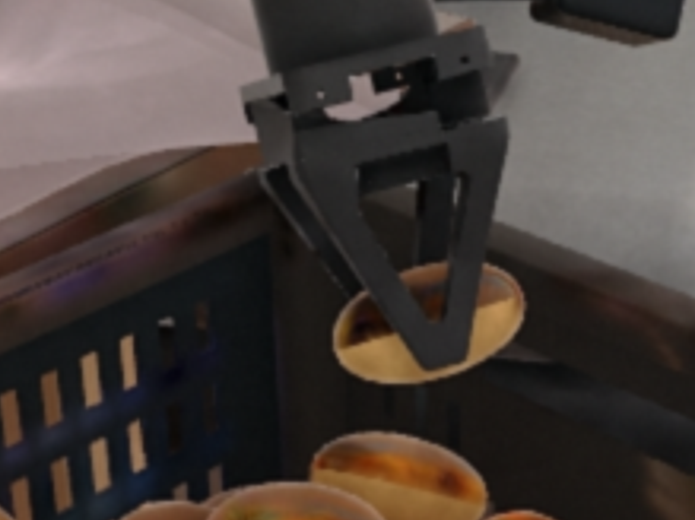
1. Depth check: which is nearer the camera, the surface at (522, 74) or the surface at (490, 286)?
The surface at (490, 286) is nearer the lens.
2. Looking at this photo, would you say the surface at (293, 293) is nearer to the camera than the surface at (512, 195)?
Yep.
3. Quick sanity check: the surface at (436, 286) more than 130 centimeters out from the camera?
Nope.
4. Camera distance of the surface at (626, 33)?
Depth: 75.0 centimeters.
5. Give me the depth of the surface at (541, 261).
Around 84.3 centimeters.
